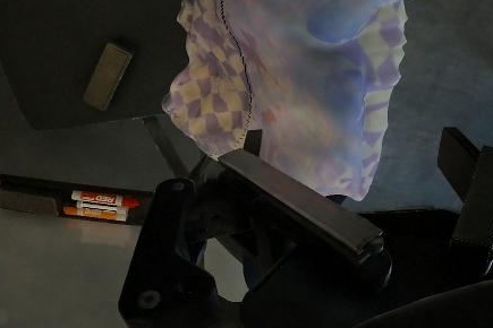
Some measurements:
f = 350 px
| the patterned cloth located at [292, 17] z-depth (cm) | 15 |
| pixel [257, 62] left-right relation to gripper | left |
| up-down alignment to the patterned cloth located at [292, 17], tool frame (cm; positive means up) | 6 |
